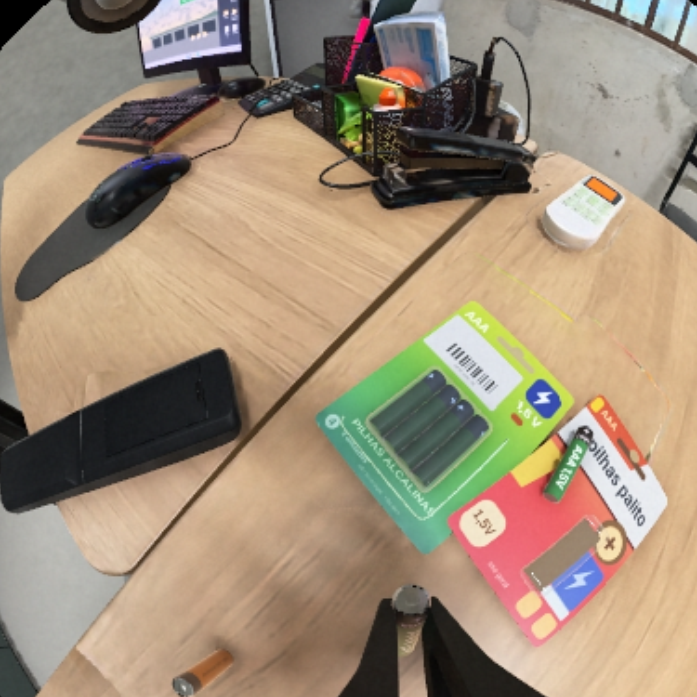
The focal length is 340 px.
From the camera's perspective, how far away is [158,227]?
0.269 meters

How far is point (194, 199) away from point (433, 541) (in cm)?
33.8

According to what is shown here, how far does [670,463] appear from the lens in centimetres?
13.6

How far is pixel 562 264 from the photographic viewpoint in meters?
0.221

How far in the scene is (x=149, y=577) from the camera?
4.98 inches

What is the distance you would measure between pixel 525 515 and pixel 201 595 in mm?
163

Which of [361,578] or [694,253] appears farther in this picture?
[694,253]

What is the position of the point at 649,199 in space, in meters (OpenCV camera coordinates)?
(1.328, -0.711, 0.989)

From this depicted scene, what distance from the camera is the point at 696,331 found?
18.6cm

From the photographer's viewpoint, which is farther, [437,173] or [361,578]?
[437,173]

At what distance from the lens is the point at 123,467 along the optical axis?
141 mm

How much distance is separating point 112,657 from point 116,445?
128mm

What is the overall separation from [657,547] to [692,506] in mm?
46

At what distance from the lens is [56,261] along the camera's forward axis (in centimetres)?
26.6

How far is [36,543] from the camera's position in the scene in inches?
28.39

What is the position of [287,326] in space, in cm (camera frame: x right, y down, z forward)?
(-3.7, -1.3, 20.0)

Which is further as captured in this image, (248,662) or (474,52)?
(474,52)
